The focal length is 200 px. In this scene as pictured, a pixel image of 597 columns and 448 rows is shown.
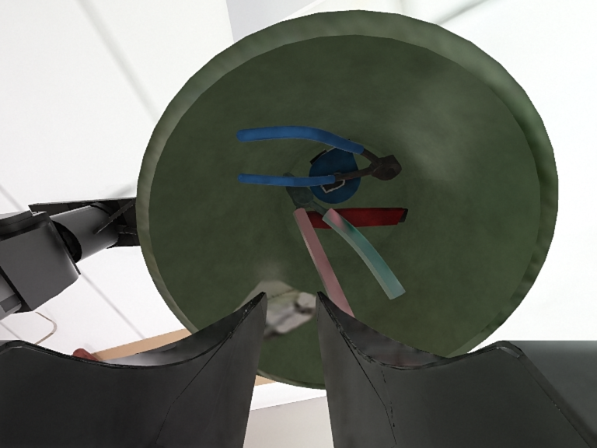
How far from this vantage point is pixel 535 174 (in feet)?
0.330

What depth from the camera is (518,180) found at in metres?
0.111

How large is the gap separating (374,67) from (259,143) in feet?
0.326

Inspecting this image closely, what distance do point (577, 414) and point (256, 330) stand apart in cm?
9.9

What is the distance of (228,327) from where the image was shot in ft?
0.224

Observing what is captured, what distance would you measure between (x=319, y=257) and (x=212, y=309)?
0.365 feet

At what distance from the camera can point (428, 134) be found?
0.153m

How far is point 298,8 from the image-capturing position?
0.206m

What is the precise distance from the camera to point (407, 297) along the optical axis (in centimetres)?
20.7

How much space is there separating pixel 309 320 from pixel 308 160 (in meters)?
0.193

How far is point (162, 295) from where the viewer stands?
0.147 m

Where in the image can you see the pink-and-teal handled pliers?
(345, 230)

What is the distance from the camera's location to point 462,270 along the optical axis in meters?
0.166

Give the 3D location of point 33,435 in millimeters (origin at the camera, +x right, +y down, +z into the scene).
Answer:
(-23, 18, 18)

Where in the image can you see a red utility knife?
(400, 215)

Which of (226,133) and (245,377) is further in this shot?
(226,133)

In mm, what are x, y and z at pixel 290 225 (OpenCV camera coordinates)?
(-12, 3, 300)

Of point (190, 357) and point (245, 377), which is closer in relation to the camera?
point (190, 357)

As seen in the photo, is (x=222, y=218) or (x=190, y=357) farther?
(x=222, y=218)
